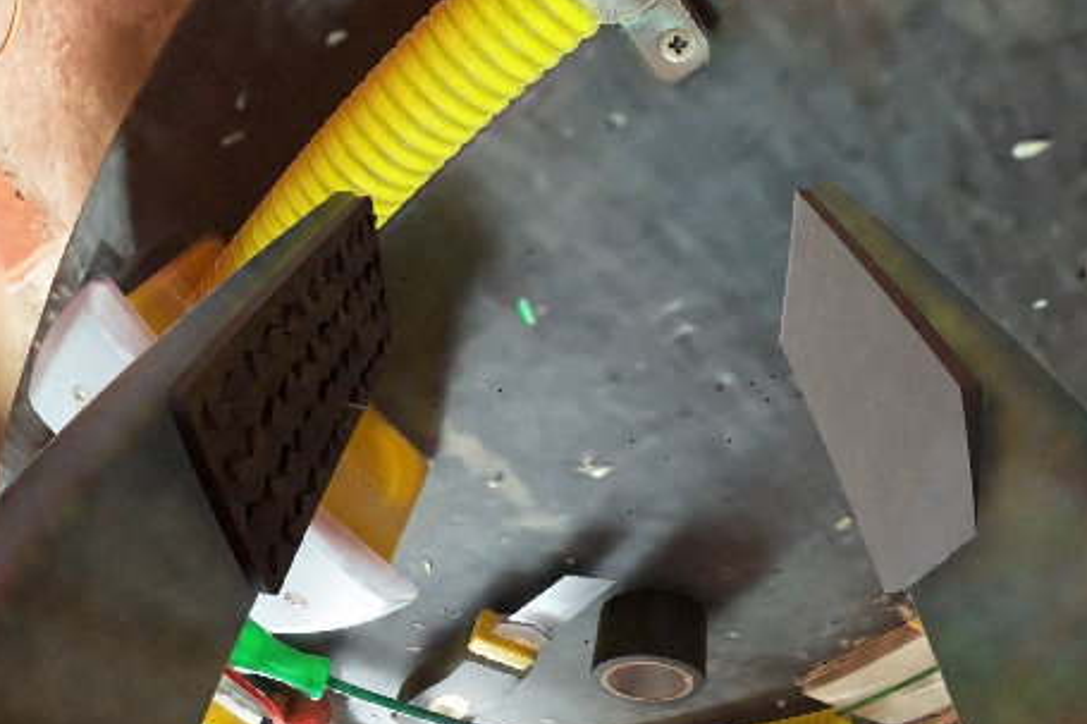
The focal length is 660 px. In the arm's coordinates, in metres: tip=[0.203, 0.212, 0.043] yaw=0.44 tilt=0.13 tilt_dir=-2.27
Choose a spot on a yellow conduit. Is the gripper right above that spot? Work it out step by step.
Yellow conduit: pixel (445, 101)
Spot straight below the gripper: (619, 155)
Error right in the image ≈ -0.029 m
Error up in the image ≈ 0.018 m
Image right, in the arm's axes = (cos(yaw), sin(yaw)) = (cos(0.44), sin(0.44)) = (0.905, 0.426)
Image up, in the arm's axes = (-sin(yaw), cos(yaw)) = (-0.426, 0.905)
Move = error right × image right + error up × image up = -0.029 × (0.905, 0.426) + 0.018 × (-0.426, 0.905) = (-0.034, 0.004) m
New position = tip + move = (0.203, 0.212) + (-0.034, 0.004) = (0.169, 0.216) m
Distance to move = √((-0.034)² + 0.004²) = 0.034 m
Lined up (within 0.02 m)? 0.034 ≥ 0.02, so no
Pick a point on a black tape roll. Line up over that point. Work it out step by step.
Black tape roll: pixel (629, 658)
Spot straight below the gripper: (619, 155)
Error right in the image ≈ 0.006 m
Error up in the image ≈ -0.153 m
Image right, in the arm's axes = (cos(yaw), sin(yaw)) = (cos(0.44), sin(0.44)) = (0.905, 0.426)
Image up, in the arm's axes = (-sin(yaw), cos(yaw)) = (-0.426, 0.905)
Move = error right × image right + error up × image up = 0.006 × (0.905, 0.426) + (-0.153) × (-0.426, 0.905) = (0.071, -0.136) m
New position = tip + move = (0.203, 0.212) + (0.071, -0.136) = (0.274, 0.076) m
Distance to move = √(0.071² + (-0.136)²) = 0.153 m
Lined up before moving (within 0.02 m)? 0.153 ≥ 0.02, so no
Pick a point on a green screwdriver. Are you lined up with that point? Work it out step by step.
Green screwdriver: pixel (252, 651)
Spot straight below the gripper: (619, 155)
Error right in the image ≈ -0.154 m
Error up in the image ≈ -0.200 m
Image right, in the arm's axes = (cos(yaw), sin(yaw)) = (cos(0.44), sin(0.44)) = (0.905, 0.426)
Image up, in the arm's axes = (-sin(yaw), cos(yaw)) = (-0.426, 0.905)
Move = error right × image right + error up × image up = -0.154 × (0.905, 0.426) + (-0.200) × (-0.426, 0.905) = (-0.054, -0.247) m
New position = tip + move = (0.203, 0.212) + (-0.054, -0.247) = (0.149, -0.035) m
Distance to move = √((-0.054)² + (-0.247)²) = 0.253 m
Lined up (within 0.02 m)? 0.253 ≥ 0.02, so no
